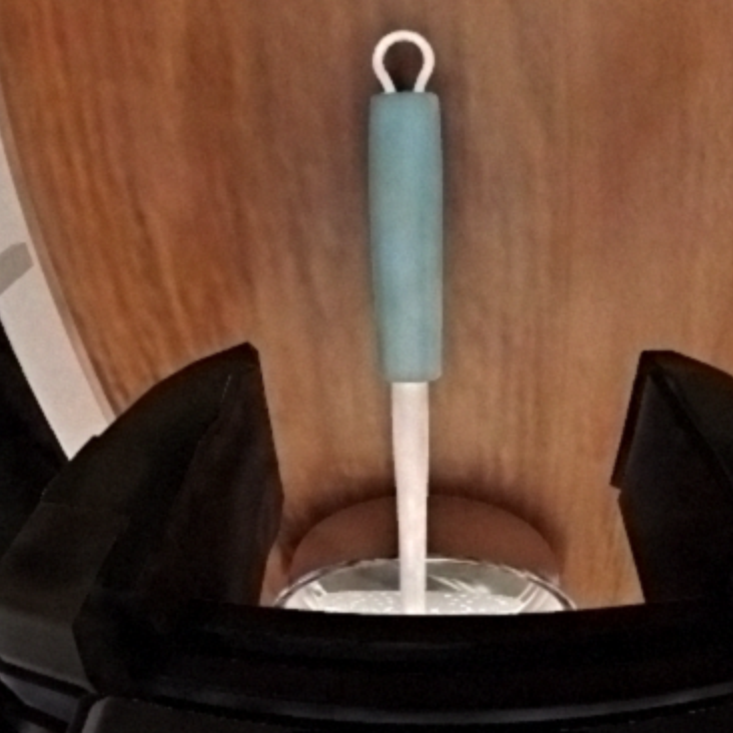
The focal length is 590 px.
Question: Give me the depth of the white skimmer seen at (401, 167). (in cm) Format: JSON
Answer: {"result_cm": 10.0}

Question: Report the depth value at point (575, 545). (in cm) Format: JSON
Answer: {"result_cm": 17.8}

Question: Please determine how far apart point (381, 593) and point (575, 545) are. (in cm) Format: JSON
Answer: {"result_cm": 6.6}

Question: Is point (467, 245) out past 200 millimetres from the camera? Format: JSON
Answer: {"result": false}

